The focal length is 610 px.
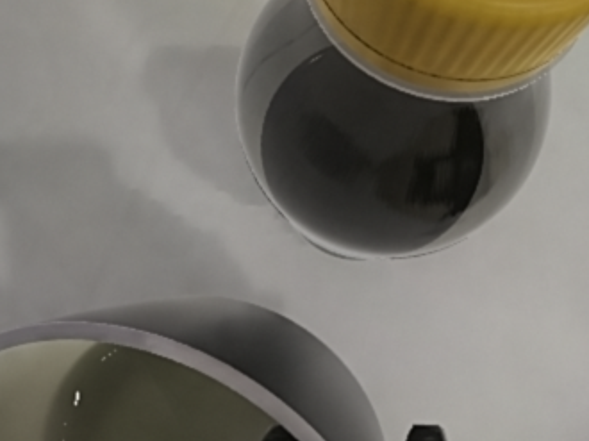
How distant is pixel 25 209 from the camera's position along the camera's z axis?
290mm

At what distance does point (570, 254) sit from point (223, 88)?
7.37 inches

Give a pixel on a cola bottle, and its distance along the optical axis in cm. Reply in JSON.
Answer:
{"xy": [318, 143], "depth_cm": 8.6}

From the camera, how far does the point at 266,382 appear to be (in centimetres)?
7.8

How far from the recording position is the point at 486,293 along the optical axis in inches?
10.86

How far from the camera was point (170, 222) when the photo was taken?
286 mm

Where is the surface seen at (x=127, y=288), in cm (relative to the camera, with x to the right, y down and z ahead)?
(-8.0, 3.3, 28.5)

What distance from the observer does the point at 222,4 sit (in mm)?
292

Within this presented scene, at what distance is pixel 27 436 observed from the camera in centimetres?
13.4

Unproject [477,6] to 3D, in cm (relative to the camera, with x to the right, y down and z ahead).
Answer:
(1.3, -1.5, 3.9)

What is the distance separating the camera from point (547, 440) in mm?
269

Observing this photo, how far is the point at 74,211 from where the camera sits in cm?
28.9
